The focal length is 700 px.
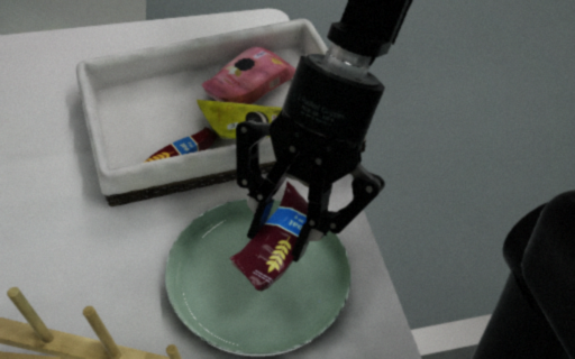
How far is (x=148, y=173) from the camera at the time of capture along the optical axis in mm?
732

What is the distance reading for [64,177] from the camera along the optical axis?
0.78 metres

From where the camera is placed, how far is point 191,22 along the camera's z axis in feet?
3.21

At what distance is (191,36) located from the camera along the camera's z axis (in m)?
0.96

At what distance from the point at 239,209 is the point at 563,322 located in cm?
33.4

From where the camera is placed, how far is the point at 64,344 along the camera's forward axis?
57.7cm

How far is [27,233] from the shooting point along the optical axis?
2.379 ft

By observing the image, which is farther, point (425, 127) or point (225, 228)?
point (425, 127)

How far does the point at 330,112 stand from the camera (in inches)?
21.69

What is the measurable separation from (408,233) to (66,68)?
0.98m

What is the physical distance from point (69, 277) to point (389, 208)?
111.7 centimetres

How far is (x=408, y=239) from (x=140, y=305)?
41.76 inches

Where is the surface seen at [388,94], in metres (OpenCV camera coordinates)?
(0.286, -0.241, 1.986)

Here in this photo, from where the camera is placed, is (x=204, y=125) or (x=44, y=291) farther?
(x=204, y=125)

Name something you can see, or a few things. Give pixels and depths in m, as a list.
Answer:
- pink snack bag (257,76): 0.861 m

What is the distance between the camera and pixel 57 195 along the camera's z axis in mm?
761

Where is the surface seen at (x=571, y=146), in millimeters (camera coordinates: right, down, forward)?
(763, -89, 1877)

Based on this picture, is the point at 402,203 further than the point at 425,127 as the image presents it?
No
